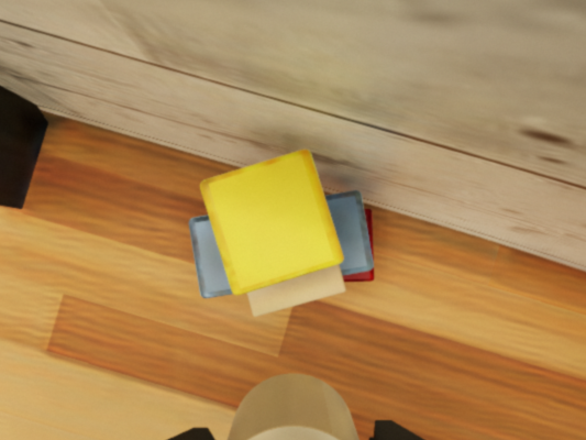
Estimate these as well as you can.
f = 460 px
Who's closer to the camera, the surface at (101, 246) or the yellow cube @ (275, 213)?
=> The yellow cube @ (275, 213)
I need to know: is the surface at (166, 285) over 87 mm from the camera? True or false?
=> True
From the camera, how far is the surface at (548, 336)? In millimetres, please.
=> Around 210 mm
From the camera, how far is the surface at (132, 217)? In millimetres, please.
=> Around 213 mm
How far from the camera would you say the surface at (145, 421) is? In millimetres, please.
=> Around 208 mm
